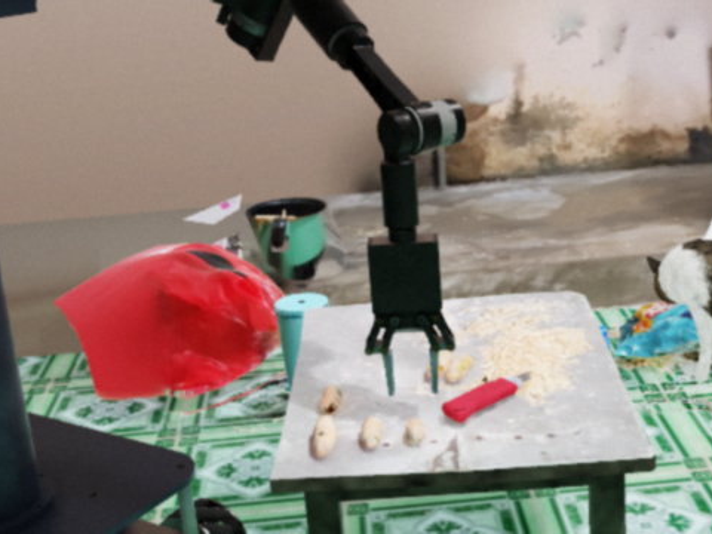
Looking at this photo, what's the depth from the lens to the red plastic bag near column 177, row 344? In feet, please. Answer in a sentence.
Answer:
The z-distance from the camera to the red plastic bag near column 177, row 344 is 7.9 ft.
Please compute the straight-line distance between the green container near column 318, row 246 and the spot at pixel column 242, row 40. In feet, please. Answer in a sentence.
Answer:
The distance of the green container near column 318, row 246 from the spot at pixel column 242, row 40 is about 3.7 ft.
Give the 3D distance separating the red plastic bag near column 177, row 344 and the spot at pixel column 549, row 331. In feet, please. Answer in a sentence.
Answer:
In the real scene, the red plastic bag near column 177, row 344 and the spot at pixel column 549, row 331 are separated by 2.8 ft, point to point.
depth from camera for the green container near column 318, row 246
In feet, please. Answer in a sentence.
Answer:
From the viewpoint of this photo, the green container near column 318, row 246 is 9.3 ft away.
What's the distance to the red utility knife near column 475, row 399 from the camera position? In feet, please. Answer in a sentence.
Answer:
Relative to the camera, the red utility knife near column 475, row 399 sits at a depth of 5.4 ft.
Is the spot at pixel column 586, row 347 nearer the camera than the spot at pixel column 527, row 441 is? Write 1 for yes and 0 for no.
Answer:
0
